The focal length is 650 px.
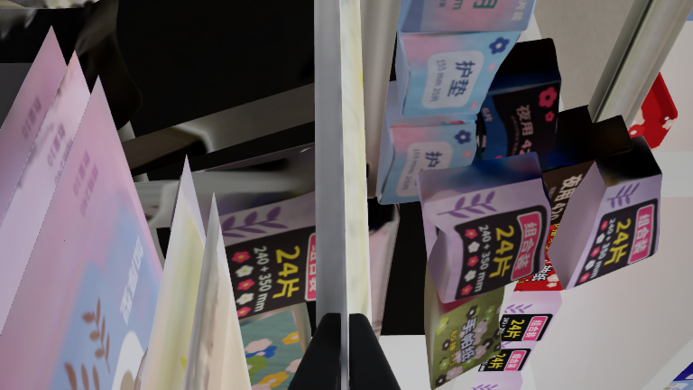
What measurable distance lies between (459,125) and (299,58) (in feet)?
1.564

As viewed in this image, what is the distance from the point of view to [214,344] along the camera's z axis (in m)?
0.318

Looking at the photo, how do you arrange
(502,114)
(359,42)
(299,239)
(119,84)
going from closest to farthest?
(359,42) → (502,114) → (299,239) → (119,84)

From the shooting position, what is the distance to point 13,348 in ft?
0.762

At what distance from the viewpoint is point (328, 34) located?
0.160m

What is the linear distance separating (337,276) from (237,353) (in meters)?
0.272

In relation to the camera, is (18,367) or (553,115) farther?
(553,115)

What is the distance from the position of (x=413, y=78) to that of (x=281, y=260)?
256 millimetres

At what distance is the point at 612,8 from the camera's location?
696mm

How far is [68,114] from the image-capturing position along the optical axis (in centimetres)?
31.6

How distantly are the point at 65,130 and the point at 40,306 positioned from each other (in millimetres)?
96

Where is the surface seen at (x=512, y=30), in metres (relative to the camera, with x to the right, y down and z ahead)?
(0.142, -0.141, 0.556)

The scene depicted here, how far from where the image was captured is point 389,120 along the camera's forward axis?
2.137ft

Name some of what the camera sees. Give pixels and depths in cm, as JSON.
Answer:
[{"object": "cream packet", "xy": [214, 366], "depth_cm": 31.4}, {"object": "small pad pack", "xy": [438, 61], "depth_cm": 57.2}]

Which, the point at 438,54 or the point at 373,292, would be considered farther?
the point at 373,292

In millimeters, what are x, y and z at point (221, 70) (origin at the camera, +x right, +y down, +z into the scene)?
(-207, -206, 1077)

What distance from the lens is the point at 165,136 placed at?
2.750 feet

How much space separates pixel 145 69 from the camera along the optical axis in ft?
3.514
